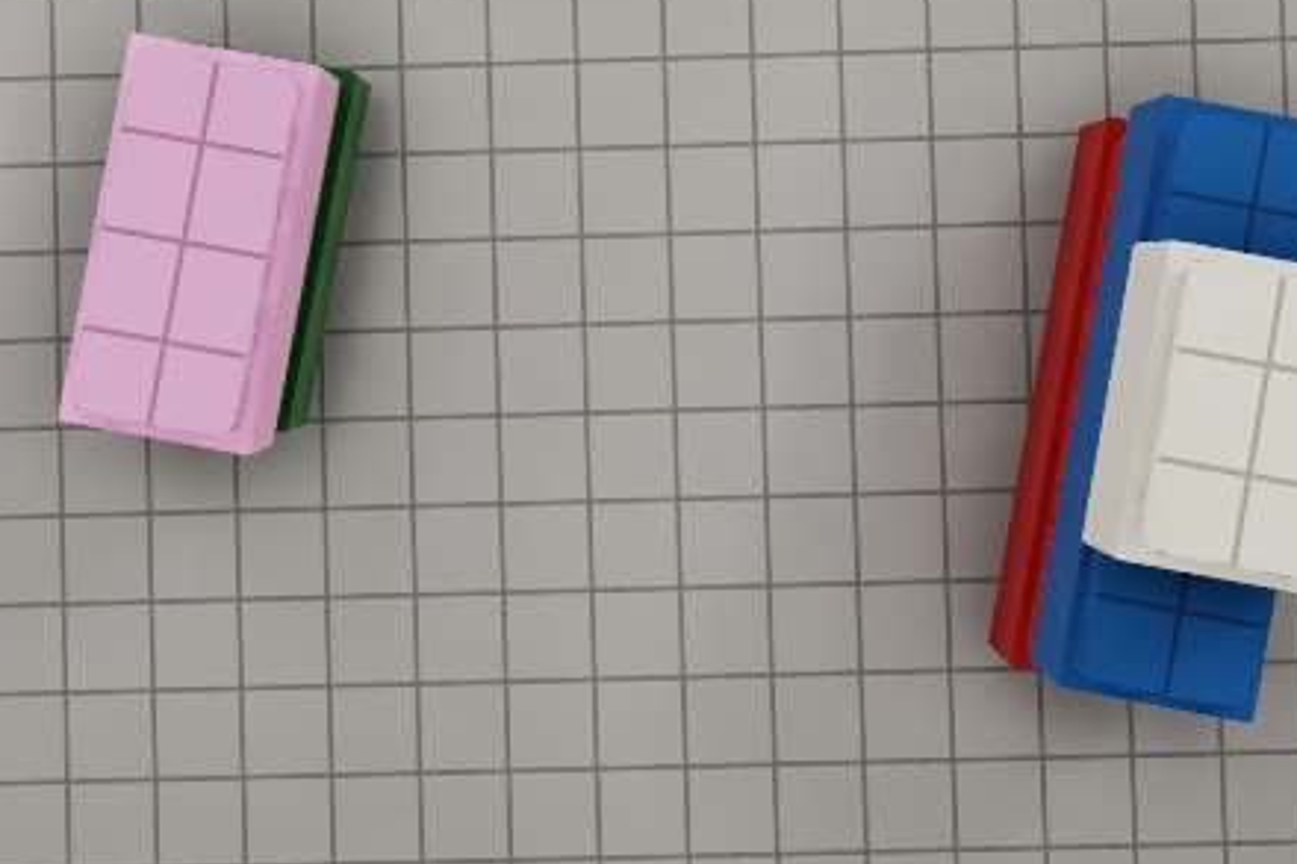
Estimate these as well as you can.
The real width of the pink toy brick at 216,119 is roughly 2cm.
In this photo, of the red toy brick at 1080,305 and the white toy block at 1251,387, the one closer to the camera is the white toy block.
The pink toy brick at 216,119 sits 15cm from the camera.
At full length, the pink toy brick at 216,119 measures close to 3cm.
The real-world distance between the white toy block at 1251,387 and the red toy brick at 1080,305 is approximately 3cm.
